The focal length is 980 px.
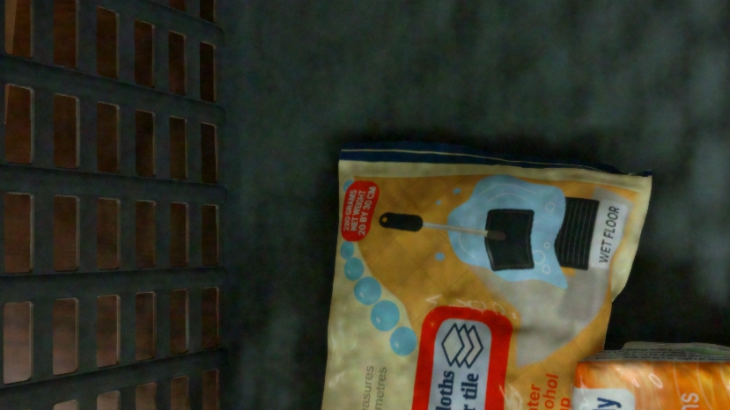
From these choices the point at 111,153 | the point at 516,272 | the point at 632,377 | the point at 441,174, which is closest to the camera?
the point at 632,377

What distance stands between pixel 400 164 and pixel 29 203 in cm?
22.3

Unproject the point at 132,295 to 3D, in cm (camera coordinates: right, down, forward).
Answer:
(-9.0, 3.5, 37.9)

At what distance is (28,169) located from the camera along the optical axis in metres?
0.329

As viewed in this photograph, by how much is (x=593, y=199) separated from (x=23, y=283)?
20.7 centimetres

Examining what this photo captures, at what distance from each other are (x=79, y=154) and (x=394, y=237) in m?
0.126

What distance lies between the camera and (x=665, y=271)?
39.2cm

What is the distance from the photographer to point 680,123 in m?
0.392

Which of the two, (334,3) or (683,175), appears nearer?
(683,175)

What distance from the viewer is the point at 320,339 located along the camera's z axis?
43.8cm

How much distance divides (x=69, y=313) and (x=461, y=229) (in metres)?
0.236

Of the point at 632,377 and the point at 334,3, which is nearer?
the point at 632,377

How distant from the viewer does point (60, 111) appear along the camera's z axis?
1.705 feet

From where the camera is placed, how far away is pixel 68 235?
515 millimetres

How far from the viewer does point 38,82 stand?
334 millimetres

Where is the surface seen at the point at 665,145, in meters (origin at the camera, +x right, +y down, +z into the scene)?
(0.122, -0.024, 0.393)

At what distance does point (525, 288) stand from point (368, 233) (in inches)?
2.77

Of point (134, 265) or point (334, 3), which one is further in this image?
point (334, 3)

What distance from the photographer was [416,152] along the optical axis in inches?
16.33

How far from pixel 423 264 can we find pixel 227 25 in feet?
0.483

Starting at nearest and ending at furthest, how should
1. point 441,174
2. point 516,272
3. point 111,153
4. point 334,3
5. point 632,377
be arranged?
point 632,377 < point 516,272 < point 441,174 < point 334,3 < point 111,153

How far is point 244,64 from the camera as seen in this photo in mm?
452

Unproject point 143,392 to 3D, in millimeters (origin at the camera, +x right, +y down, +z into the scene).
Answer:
(-113, 95, 498)
